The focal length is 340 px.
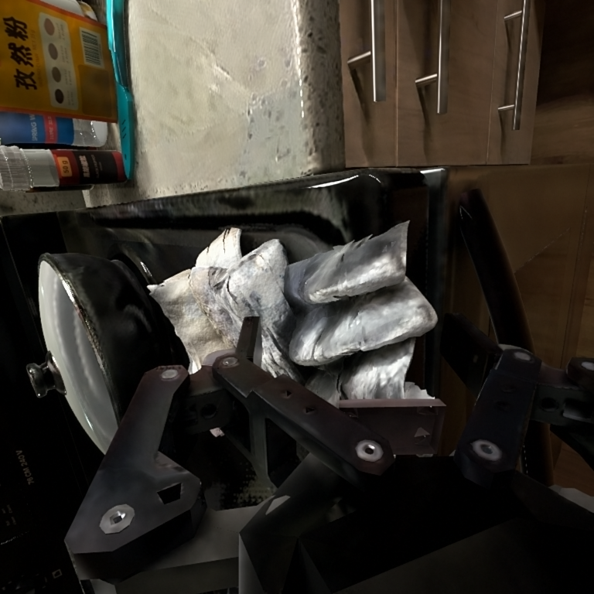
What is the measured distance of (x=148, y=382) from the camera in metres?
0.10

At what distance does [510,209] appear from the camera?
268 mm

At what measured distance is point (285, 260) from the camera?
208mm

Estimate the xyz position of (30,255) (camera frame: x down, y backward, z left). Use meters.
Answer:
(-0.063, -0.513, 0.405)

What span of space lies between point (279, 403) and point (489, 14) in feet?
2.13

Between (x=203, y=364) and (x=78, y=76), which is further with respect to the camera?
(x=78, y=76)

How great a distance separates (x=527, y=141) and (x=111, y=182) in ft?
2.62

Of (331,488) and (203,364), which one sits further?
(203,364)

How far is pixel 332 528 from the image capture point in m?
0.06

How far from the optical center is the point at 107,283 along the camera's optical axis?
345 mm

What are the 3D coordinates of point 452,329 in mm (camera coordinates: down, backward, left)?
(15, -150, -69)

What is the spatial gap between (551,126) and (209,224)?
92.1cm

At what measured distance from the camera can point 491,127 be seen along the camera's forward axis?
1.821 feet

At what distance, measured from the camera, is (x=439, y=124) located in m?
0.42

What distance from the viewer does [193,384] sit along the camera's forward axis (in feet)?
0.36

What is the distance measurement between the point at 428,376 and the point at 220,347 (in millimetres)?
143

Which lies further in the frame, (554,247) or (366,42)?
(554,247)
